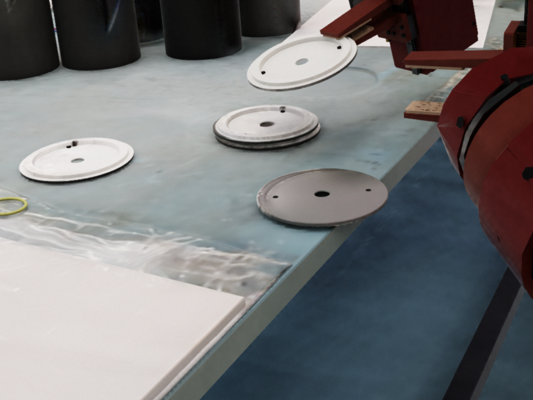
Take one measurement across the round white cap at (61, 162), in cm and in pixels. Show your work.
Physical size ≈ 9.3 cm
Opposite edges: (19, 170), (133, 151)
Size in the image = √((133 − 19)² + (170 − 151)²) = 116 px
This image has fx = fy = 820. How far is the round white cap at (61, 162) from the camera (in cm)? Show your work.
Depth = focal length × physical size / size in the image = 820 × 9.3 / 116 = 65.7 cm
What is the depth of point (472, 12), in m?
0.763
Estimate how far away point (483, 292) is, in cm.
198.1
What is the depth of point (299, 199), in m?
0.578
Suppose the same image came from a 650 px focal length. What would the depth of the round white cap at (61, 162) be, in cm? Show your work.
Depth = focal length × physical size / size in the image = 650 × 9.3 / 116 = 52.1 cm
